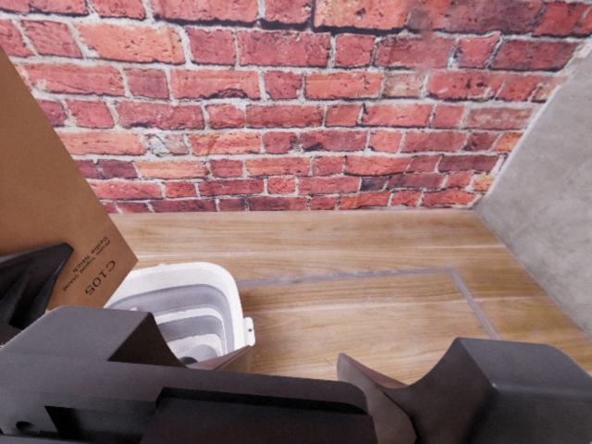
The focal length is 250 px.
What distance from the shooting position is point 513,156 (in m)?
0.755

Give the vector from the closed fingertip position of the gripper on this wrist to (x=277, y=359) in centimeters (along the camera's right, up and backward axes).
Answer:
(-3.5, -19.4, -35.5)

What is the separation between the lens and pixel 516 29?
1.784 ft

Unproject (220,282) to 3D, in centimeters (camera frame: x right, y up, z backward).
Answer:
(-12.1, -9.7, -40.9)

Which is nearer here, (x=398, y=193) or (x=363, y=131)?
(x=363, y=131)

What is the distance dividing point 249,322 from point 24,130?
0.301 m

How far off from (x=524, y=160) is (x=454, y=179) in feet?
0.572

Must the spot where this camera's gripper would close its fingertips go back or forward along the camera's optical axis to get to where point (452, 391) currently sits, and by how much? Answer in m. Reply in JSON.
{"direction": "back", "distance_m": 0.100}

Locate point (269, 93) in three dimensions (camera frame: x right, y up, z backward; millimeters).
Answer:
(-60, 292, -579)

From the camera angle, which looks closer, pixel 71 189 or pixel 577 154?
pixel 71 189

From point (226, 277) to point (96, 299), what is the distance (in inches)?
6.38

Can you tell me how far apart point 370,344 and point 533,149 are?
696 mm

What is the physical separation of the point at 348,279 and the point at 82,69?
742mm

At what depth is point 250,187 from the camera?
2.495ft

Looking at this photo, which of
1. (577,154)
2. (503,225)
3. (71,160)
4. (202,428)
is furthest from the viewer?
(503,225)

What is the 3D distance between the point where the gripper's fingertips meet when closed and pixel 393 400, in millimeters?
86

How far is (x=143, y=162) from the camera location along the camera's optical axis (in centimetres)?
66.4

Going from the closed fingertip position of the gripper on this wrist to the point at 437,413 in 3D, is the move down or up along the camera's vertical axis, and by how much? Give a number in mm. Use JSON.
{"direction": "up", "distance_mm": 38}

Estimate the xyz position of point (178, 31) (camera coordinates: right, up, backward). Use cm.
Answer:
(-22.3, 36.3, -48.5)

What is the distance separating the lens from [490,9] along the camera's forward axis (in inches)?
20.59

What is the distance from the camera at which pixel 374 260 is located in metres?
0.701

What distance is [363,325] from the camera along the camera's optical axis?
0.566 metres

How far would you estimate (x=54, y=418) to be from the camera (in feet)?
0.120

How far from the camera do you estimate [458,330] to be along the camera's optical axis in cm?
57.1

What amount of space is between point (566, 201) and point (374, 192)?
460 mm

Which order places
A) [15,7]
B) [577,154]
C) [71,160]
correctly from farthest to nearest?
[577,154] > [15,7] > [71,160]

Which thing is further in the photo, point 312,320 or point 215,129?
point 215,129
